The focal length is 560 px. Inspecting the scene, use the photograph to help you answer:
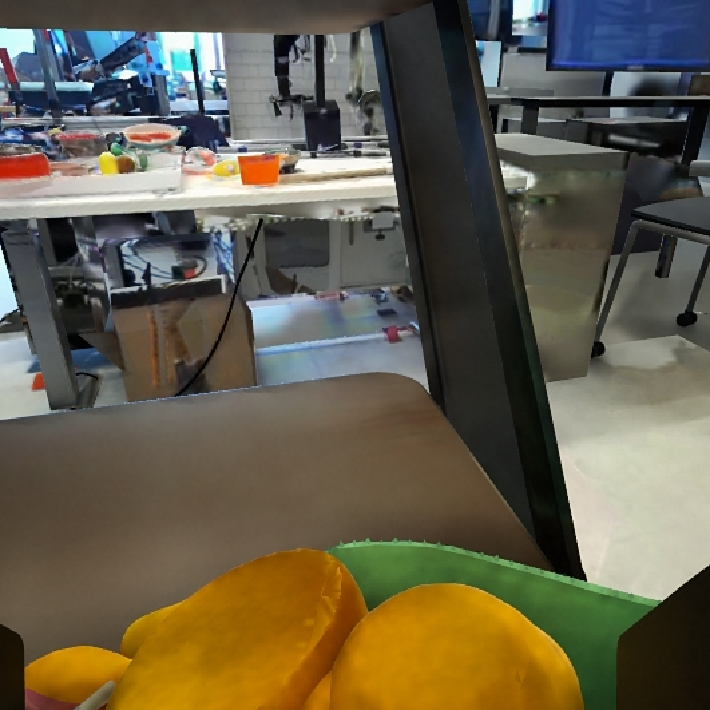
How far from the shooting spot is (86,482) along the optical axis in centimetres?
15.1

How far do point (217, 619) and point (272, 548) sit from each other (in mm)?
61

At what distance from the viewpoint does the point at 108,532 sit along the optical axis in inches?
5.28

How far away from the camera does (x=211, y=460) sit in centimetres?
15.8

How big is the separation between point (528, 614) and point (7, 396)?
1811 mm

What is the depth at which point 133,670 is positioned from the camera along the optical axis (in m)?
0.063

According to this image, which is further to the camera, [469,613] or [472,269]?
[472,269]

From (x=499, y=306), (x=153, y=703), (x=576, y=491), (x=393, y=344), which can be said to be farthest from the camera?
(x=393, y=344)

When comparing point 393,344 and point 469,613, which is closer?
point 469,613

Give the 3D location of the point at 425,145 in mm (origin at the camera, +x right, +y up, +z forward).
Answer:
(25, 73, 195)

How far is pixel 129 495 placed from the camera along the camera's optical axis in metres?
0.146

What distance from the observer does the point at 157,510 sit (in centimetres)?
14.1

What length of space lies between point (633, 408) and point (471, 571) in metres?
1.589

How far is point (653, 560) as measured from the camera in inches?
40.47

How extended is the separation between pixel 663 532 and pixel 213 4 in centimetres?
122.5

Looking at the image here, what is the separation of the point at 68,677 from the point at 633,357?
6.366ft

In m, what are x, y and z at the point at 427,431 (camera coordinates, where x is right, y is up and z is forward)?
(0.022, -0.023, 0.169)

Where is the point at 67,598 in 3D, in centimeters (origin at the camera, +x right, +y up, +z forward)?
(-5.9, -5.0, 11.7)

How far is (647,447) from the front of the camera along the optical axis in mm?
1343

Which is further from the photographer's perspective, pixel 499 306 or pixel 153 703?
pixel 499 306

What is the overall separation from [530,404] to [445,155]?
10.7cm

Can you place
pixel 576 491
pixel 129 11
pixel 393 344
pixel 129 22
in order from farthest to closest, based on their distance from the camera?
pixel 393 344, pixel 576 491, pixel 129 22, pixel 129 11

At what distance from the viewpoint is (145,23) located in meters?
0.196
